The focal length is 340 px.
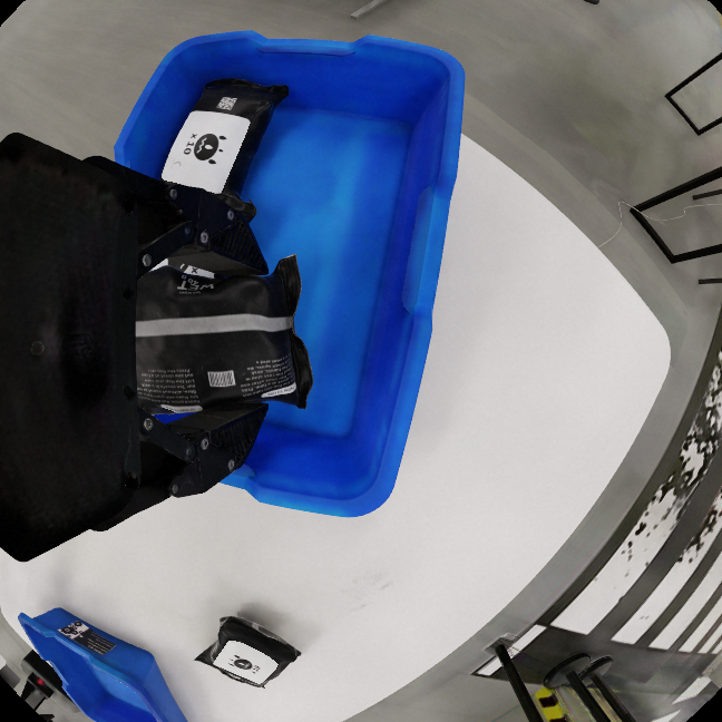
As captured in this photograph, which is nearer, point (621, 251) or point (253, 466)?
point (253, 466)

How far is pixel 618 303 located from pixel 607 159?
1328 mm

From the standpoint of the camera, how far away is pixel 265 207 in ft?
0.793

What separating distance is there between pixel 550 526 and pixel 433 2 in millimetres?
1959

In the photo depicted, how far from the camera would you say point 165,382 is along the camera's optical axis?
0.147 meters

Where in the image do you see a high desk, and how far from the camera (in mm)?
(682, 257), 916 mm

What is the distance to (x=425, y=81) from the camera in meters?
0.187

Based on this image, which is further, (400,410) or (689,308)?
(689,308)

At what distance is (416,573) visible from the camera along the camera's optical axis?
26.5cm

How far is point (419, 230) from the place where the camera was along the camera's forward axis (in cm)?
17.9

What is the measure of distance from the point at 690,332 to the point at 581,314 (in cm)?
152.8

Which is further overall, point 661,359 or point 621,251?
point 621,251

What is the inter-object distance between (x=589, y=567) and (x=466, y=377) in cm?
156.7

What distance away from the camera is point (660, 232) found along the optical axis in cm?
99.1

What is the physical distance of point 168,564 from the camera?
0.860 feet

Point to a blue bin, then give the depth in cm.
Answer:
(143, 661), 24.5 cm

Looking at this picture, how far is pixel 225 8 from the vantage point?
0.894 m

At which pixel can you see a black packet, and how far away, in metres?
(221, 114), 0.193 metres

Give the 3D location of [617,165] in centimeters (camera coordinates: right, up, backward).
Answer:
(109.9, 82.9, -97.1)

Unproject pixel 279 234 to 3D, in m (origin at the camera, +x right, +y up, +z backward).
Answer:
(-0.064, 0.097, -0.243)
